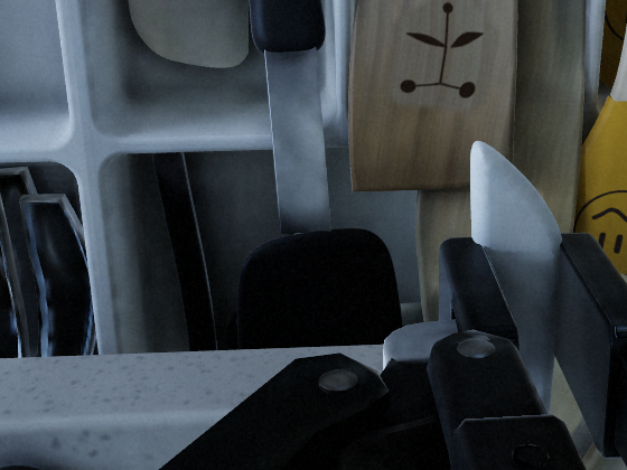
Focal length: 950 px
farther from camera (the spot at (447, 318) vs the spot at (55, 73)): The spot at (55, 73)
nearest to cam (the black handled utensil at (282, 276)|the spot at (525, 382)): The spot at (525, 382)
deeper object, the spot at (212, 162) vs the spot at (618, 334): The spot at (212, 162)
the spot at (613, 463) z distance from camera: 27 centimetres
